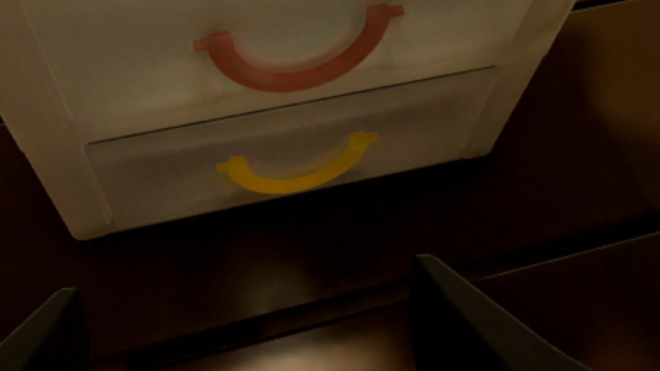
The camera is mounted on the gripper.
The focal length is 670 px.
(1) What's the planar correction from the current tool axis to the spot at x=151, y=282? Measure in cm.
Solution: left: 2.7 / down: 5.1
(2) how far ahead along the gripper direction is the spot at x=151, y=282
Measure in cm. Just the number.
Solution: 6.0
